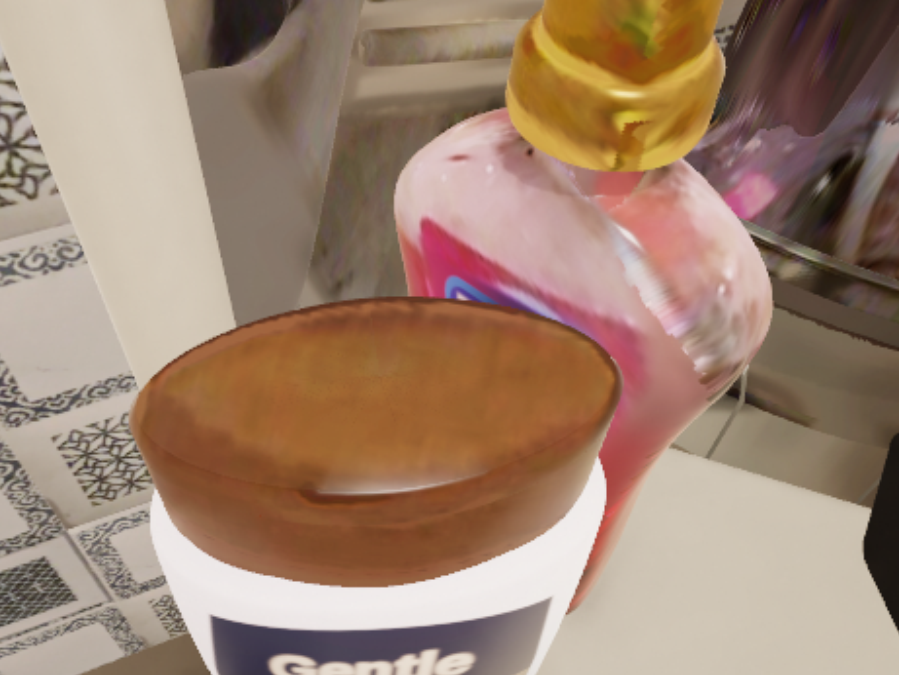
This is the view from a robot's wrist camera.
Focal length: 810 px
Query: Measure the sideways offset of the white bottle seen at (x=414, y=424) from the jaws.
Result: Right: 0.1 inches.
Query: Measure the sideways offset of pixel (x=605, y=666) from the jaws.
Result: Right: 3.2 inches.
Query: Measure the sideways offset of the grey corner shelf rack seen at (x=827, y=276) from the jaws.
Result: Right: 8.9 inches.
Query: Measure the sideways offset of pixel (x=219, y=564) from the jaws.
Result: Left: 1.1 inches.
Query: How far up or down in the gripper frame must the TCP shift to be aligned with pixel (x=605, y=666)?
Result: Down: 7.4 inches.
